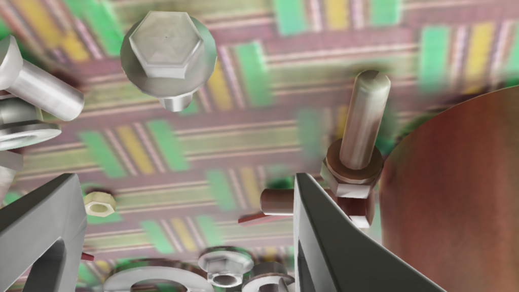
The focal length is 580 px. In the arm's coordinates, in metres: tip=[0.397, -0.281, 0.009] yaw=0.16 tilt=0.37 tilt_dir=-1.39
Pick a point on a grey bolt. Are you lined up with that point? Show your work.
Grey bolt: at (23, 81)
Spot straight below the gripper: (196, 77)
Error right in the image ≈ -0.051 m
Error up in the image ≈ -0.012 m
Image right, in the arm's axes = (cos(yaw), sin(yaw)) = (cos(0.16), sin(0.16)) = (0.987, 0.159)
Image up, in the arm's axes = (-sin(yaw), cos(yaw)) = (-0.159, 0.987)
Move = error right × image right + error up × image up = -0.051 × (0.987, 0.159) + (-0.012) × (-0.159, 0.987) = (-0.048, -0.020) m
Goal = tip + move = (0.397, -0.281) + (-0.048, -0.020) = (0.349, -0.301) m
Length of the move = √((-0.048)² + (-0.020)²) = 0.052 m
Lined up (within 0.02 m)? 0.052 ≥ 0.02, so no
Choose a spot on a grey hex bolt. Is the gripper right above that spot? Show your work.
Grey hex bolt: at (174, 39)
Spot straight below the gripper: (196, 77)
Error right in the image ≈ -0.006 m
Error up in the image ≈ 0.009 m
Image right, in the arm's axes = (cos(yaw), sin(yaw)) = (cos(0.16), sin(0.16)) = (0.987, 0.159)
Image up, in the arm's axes = (-sin(yaw), cos(yaw)) = (-0.159, 0.987)
Move = error right × image right + error up × image up = -0.006 × (0.987, 0.159) + 0.009 × (-0.159, 0.987) = (-0.007, 0.008) m
Goal = tip + move = (0.397, -0.281) + (-0.007, 0.008) = (0.390, -0.273) m
Length of the move = √((-0.007)² + 0.008²) = 0.011 m
Lined up (within 0.02 m)? 0.011 < 0.02, so yes
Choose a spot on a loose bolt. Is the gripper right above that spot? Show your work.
Loose bolt: at (344, 157)
Spot straight below the gripper: (196, 77)
Error right in the image ≈ 0.044 m
Error up in the image ≈ -0.048 m
Image right, in the arm's axes = (cos(yaw), sin(yaw)) = (cos(0.16), sin(0.16)) = (0.987, 0.159)
Image up, in the arm's axes = (-sin(yaw), cos(yaw)) = (-0.159, 0.987)
Move = error right × image right + error up × image up = 0.044 × (0.987, 0.159) + (-0.048) × (-0.159, 0.987) = (0.051, -0.040) m
Goal = tip + move = (0.397, -0.281) + (0.051, -0.040) = (0.448, -0.321) m
Length of the move = √(0.051² + (-0.040)²) = 0.065 m
Lined up (within 0.02 m)? 0.065 ≥ 0.02, so no
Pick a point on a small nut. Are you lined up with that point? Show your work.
Small nut: at (107, 206)
Spot straight below the gripper: (196, 77)
Error right in the image ≈ -0.045 m
Error up in the image ≈ -0.091 m
Image right, in the arm's axes = (cos(yaw), sin(yaw)) = (cos(0.16), sin(0.16)) = (0.987, 0.159)
Image up, in the arm's axes = (-sin(yaw), cos(yaw)) = (-0.159, 0.987)
Move = error right × image right + error up × image up = -0.045 × (0.987, 0.159) + (-0.091) × (-0.159, 0.987) = (-0.030, -0.097) m
Goal = tip + move = (0.397, -0.281) + (-0.030, -0.097) = (0.367, -0.378) m
Length of the move = √((-0.030)² + (-0.097)²) = 0.102 m
Lined up (within 0.02 m)? 0.102 ≥ 0.02, so no
